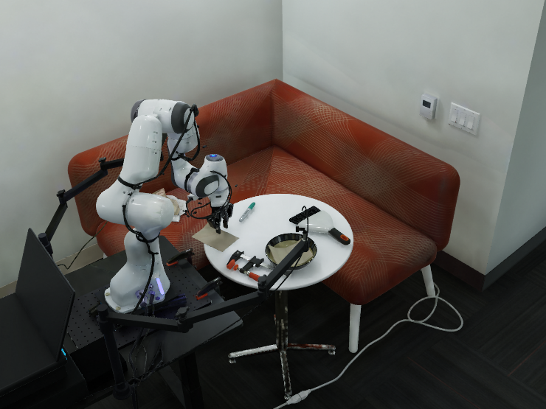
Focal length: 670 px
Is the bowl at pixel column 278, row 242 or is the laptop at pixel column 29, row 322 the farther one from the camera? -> The bowl
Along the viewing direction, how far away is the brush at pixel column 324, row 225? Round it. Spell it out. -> Two hundred seventy centimetres
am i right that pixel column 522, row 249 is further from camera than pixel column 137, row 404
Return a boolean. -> True
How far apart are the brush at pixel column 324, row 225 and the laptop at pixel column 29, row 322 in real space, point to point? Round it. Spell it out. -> One hundred twenty centimetres
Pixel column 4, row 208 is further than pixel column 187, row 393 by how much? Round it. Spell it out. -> Fifty-four centimetres
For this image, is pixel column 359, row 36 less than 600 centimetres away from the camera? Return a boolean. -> True
